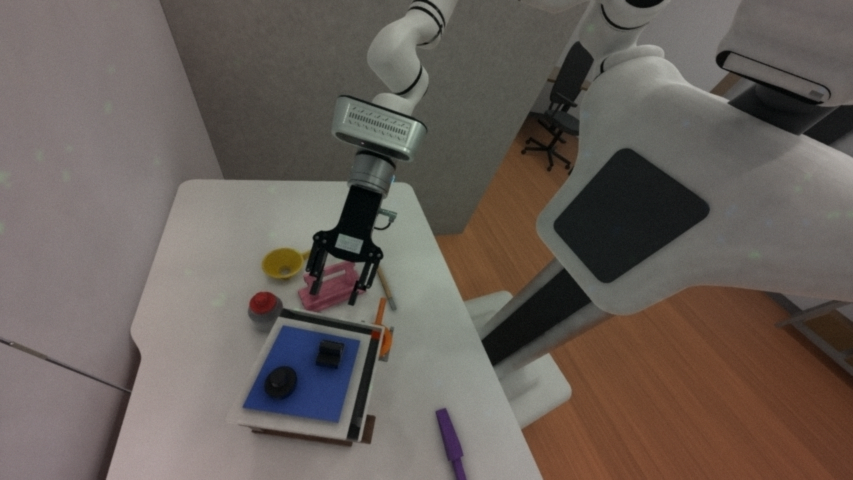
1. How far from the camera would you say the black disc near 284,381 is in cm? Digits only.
27.8
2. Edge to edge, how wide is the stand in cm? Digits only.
14.7
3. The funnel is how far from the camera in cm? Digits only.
53.3
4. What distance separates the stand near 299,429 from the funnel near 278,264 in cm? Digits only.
33.6
